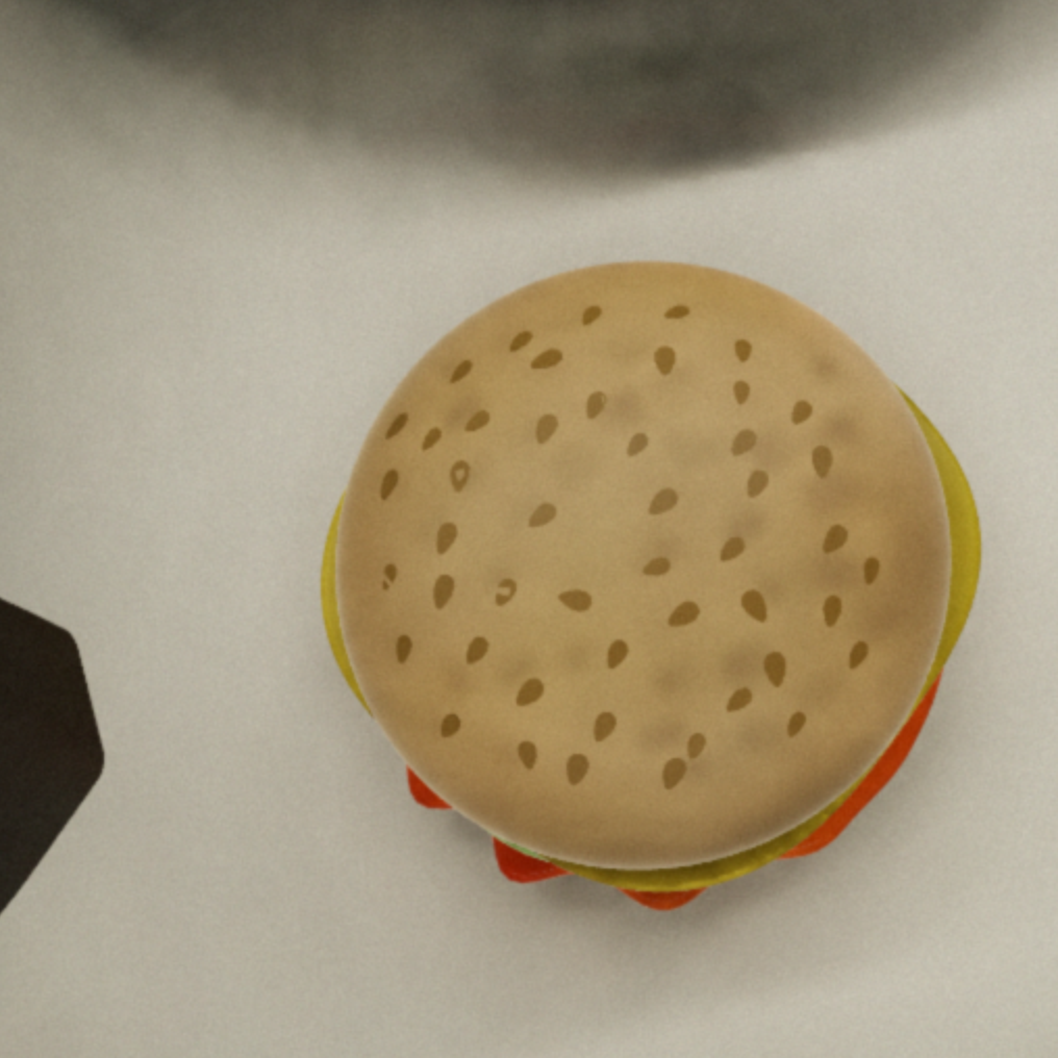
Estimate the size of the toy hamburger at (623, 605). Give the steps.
Real size: about 6.3 cm
Edges: (452, 809), (849, 337)
Size in the image = sqrt((849 - 452)^2 + (809 - 337)^2) = 617 px
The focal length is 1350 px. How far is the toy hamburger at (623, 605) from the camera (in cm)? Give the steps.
Distance = focal length * real size / size in the image = 1350 * 6.3 / 617 = 13.8 cm
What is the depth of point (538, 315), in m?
0.138
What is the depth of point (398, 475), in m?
0.135
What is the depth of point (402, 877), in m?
0.186
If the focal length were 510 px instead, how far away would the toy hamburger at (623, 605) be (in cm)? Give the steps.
Distance = focal length * real size / size in the image = 510 * 6.3 / 617 = 5.2 cm
